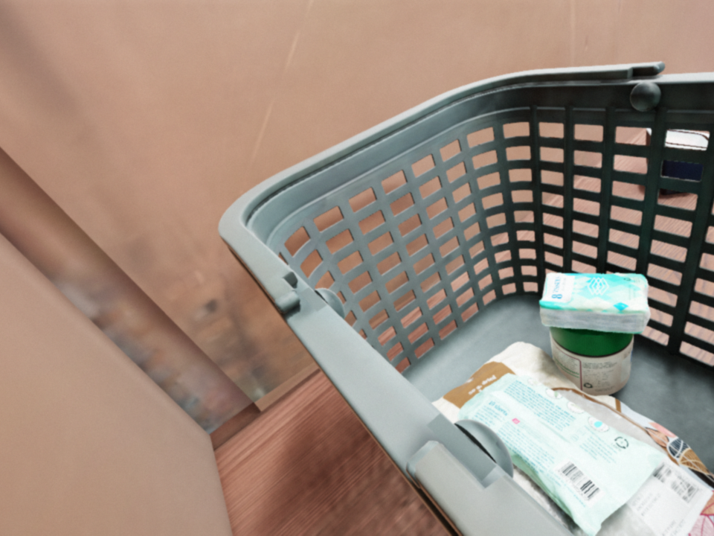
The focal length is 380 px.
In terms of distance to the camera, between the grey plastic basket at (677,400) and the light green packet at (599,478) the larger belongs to the grey plastic basket.
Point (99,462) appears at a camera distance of 11 inches.
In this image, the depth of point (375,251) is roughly 20 inches.
